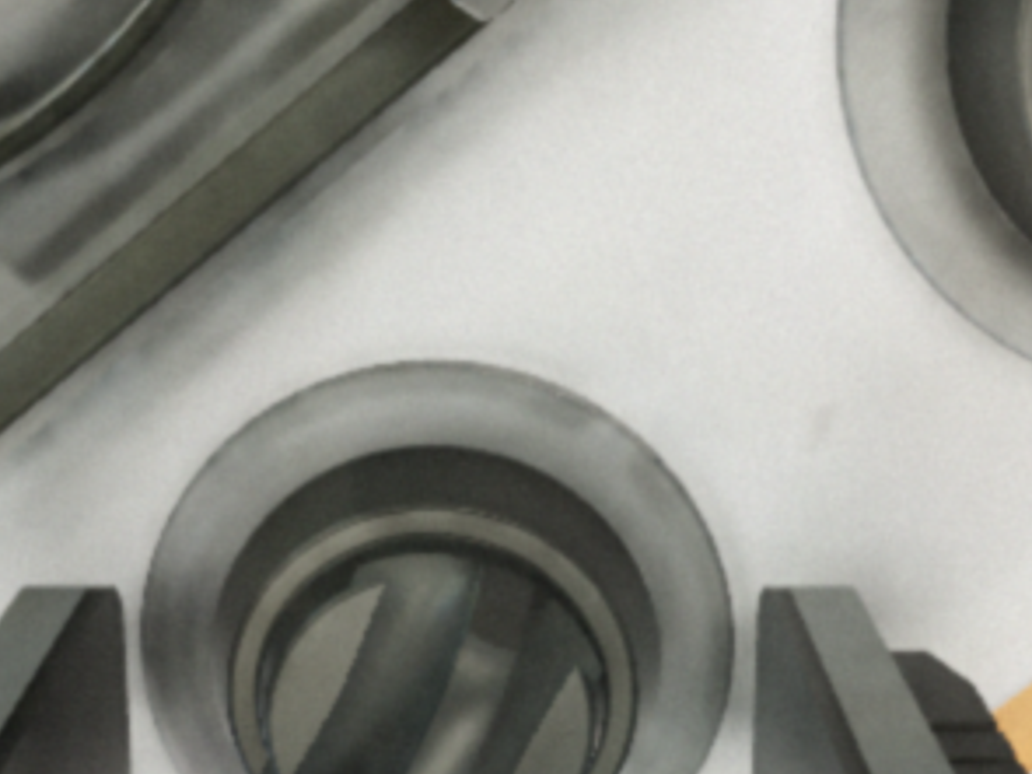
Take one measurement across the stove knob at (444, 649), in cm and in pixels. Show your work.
Real size ~ 3.5 cm
Endpoints: (210, 649), (660, 649)
Size in the image = 660 - 210 = 450 px
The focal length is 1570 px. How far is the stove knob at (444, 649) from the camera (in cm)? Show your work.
Depth = focal length * real size / size in the image = 1570 * 3.5 / 450 = 12.2 cm
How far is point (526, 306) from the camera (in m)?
0.13
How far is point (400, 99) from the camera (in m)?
0.11
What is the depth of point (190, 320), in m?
0.13
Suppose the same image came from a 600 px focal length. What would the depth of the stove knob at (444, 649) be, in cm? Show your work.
Depth = focal length * real size / size in the image = 600 * 3.5 / 450 = 4.7 cm
